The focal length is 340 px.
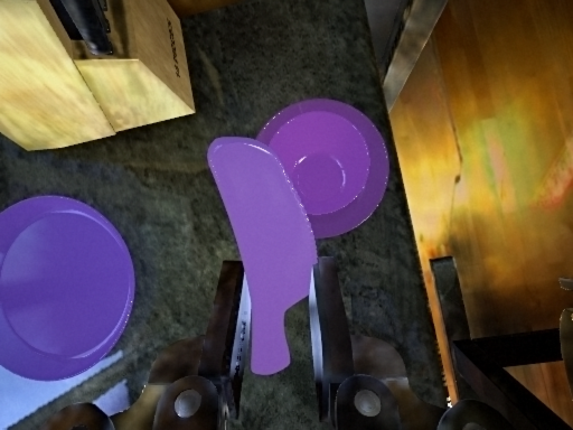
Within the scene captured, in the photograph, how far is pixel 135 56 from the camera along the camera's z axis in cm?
23.9

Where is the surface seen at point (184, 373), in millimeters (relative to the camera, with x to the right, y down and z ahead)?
(-23, 35, 75)

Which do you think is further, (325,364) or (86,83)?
(86,83)

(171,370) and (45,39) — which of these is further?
(45,39)

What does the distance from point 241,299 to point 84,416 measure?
4.0cm

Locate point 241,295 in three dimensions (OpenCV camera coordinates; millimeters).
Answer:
(-12, 21, 90)

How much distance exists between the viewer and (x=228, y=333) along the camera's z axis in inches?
3.15

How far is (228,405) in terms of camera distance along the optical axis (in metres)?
0.08

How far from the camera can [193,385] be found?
6.7 cm

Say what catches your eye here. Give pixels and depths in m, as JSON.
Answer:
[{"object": "purple knife", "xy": [249, 202], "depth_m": 0.070}, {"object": "black-handled knife", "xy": [90, 17], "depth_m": 0.195}]

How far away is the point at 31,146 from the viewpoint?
13.55 inches

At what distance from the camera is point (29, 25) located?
18.5cm

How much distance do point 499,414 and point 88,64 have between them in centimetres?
28.3

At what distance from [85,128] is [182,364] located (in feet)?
1.07

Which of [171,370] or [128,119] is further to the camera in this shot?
[128,119]

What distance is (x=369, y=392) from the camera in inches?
2.60

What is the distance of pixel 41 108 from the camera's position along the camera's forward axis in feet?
0.90

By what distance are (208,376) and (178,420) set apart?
0.037 ft
